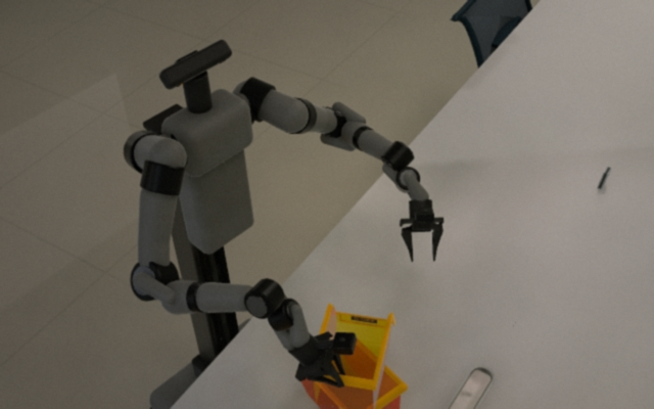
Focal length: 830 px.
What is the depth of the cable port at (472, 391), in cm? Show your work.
Actual span: about 6.2 cm
Edges: (461, 384), (483, 398)
Apparent span = sqrt((483 - 461)^2 + (398 - 384)^2) = 26 px
Distance = focal length * actual span / apparent span = 830 * 6.2 / 26 = 197.9 cm
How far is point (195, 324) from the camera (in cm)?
257.1
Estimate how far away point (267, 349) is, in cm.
211.6
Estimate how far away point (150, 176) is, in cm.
174.9
